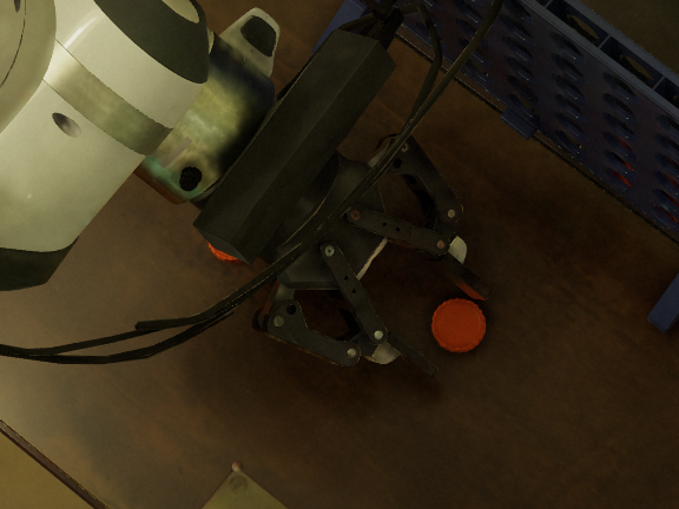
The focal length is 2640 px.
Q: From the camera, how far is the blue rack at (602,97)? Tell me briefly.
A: 1.37 meters.
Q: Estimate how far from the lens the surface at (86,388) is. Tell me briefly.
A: I'd say 1.55 meters.
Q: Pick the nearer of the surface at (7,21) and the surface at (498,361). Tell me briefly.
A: Pretty sure it's the surface at (7,21).
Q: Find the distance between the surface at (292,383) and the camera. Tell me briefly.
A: Depth: 1.54 meters.
